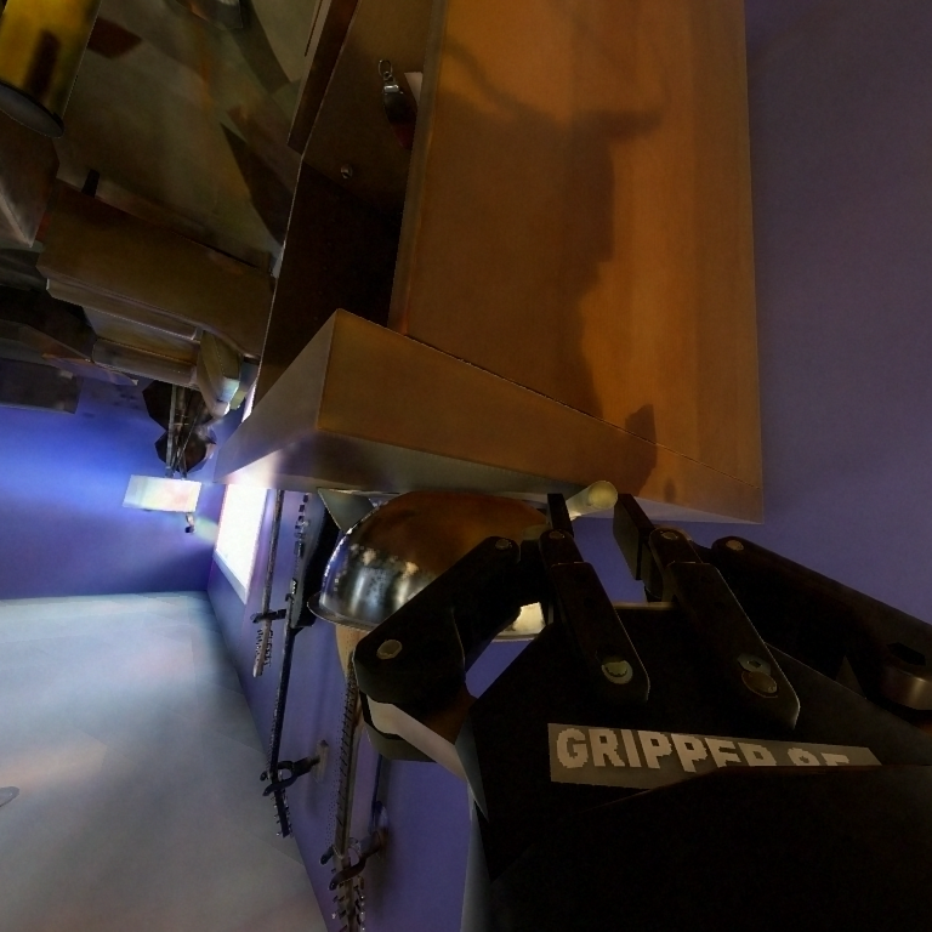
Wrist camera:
Query: Measured only along the gripper's pointing direction, how far away from the fingertips is the point at 568,56? (Unit: millimetres)
Result: approximately 80 mm
Query: Do we move right or left to line up with the point at 661,121?
Result: right
Query: If the gripper moves 300 mm in the direction it points, is it still short of the point at 661,121, or not? Reply YES or NO.
Result: NO
Query: pointing at the point at 688,158: required horizontal and vertical move
(Unit: millimetres)
Result: right: 96 mm / up: 211 mm
Query: Report the horizontal and vertical correction that brings the gripper in line with the point at 568,56. (Unit: millimetres)
Result: left: 10 mm / up: 207 mm
